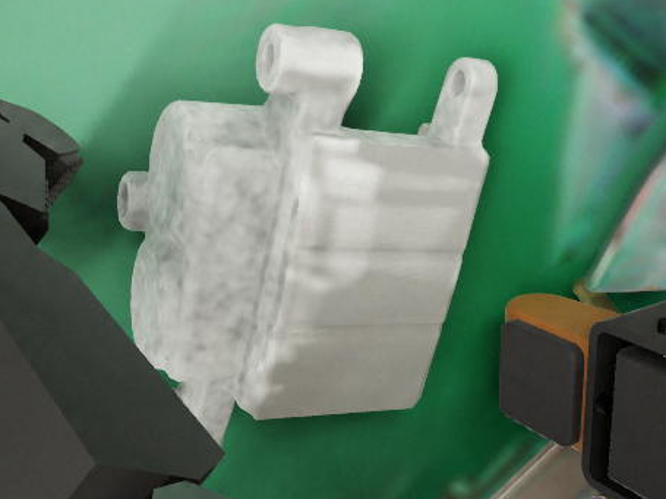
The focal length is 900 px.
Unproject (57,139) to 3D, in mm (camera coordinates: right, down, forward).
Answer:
(-52, -21, 172)

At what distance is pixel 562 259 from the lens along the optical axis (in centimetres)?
22.2

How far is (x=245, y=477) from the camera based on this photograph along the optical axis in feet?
0.829

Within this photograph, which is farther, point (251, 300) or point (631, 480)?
point (251, 300)

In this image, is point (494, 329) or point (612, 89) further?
point (494, 329)

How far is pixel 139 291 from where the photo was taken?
0.208 m

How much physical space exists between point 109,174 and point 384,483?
0.112m

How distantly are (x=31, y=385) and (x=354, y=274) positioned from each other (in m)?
0.119

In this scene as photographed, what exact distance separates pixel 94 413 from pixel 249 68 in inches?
5.78

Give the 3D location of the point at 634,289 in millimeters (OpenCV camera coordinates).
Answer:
(72, 9, 213)

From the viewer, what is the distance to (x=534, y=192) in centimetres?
21.6

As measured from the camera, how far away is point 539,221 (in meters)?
0.218

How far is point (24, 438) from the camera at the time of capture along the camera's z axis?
72 mm

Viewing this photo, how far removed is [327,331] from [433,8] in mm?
76

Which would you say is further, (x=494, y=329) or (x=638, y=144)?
(x=494, y=329)

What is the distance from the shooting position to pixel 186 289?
184 mm

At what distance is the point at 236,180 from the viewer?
17.7cm
